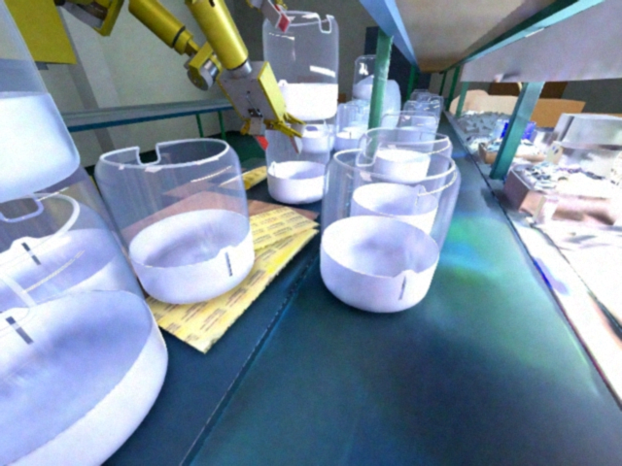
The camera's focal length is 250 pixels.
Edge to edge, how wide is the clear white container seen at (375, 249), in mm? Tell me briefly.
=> Somewhere near 159 millimetres.
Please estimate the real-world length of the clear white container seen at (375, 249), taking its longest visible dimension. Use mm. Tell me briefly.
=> Somewhere around 249 millimetres.
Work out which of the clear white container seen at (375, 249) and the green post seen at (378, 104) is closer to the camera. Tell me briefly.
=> The clear white container, I think.
